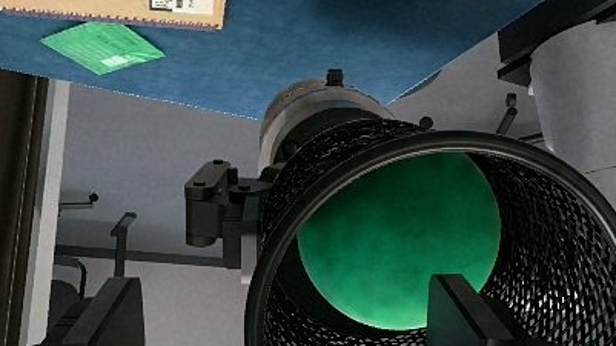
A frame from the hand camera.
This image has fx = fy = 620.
Q: What's the distance to the green packet @ (117,49) from the camera position?
A: 62.9 cm
Q: Camera-to-spot at pixel (351,166) range?
A: 12.8 cm
Q: Depth estimate for the spot at pixel (268,79), please.
A: 71.0 cm
Q: From where this photo was taken, how far away is the spot at pixel (595,168)?
A: 58.2 cm
Q: How much depth separates the spot at pixel (601,37) from the spot at pixel (274,88)?
A: 13.4 cm
Q: camera to the spot at pixel (364,8) distance pls
A: 58.2 cm
Q: Is the spot at pixel (549,225) in excess of 40 cm from the lens? Answer yes or no.
A: no
Q: Judging from the image, how far is the spot at pixel (601,37) from the spot at pixel (595,168)?
A: 12.3 cm
